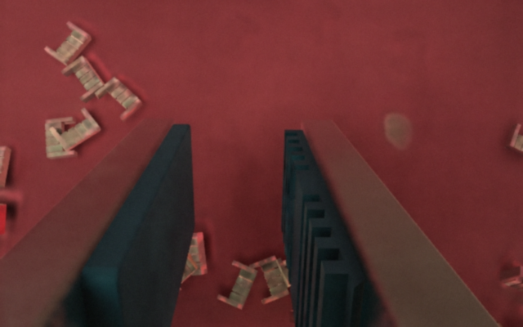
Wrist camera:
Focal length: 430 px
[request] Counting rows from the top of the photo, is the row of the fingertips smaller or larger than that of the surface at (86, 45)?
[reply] Larger
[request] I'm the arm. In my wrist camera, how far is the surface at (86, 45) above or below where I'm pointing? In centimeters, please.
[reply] Up: 1.9 cm
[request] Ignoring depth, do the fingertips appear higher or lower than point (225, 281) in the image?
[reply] Higher
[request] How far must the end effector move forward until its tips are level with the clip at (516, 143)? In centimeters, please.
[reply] Around 4.9 cm
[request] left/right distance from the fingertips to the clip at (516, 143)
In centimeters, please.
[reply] Right: 8.6 cm
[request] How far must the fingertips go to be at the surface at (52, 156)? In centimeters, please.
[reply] Around 6.9 cm
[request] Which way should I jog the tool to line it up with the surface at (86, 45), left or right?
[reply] Left
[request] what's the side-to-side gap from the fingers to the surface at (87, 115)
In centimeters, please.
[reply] Left: 4.5 cm
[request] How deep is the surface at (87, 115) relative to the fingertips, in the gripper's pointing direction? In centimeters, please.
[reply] Around 4.7 cm
